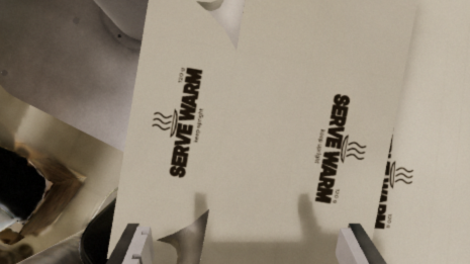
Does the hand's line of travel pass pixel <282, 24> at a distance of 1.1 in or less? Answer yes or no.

no

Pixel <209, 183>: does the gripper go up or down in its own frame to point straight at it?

down

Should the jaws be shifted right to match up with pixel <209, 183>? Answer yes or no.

no

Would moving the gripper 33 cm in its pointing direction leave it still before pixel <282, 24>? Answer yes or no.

no

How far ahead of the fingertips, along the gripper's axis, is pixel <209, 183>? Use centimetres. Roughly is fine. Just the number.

11

